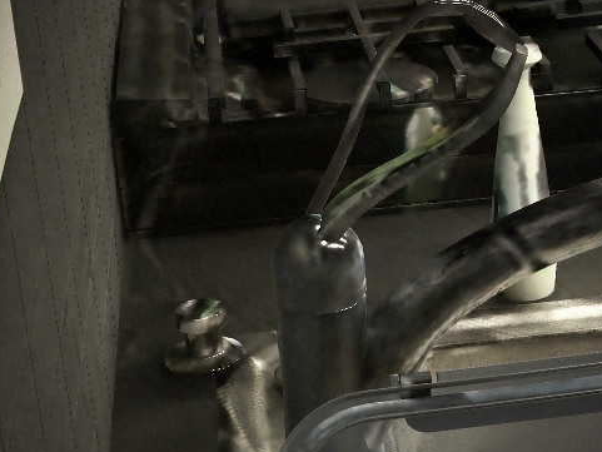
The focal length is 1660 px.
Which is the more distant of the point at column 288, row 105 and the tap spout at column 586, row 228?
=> the point at column 288, row 105
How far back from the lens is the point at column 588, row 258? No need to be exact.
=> approximately 115 centimetres
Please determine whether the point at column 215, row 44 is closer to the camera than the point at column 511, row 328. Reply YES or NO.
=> NO
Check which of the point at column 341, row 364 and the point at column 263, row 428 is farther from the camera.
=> the point at column 263, row 428
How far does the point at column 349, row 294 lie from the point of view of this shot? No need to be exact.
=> approximately 74 centimetres
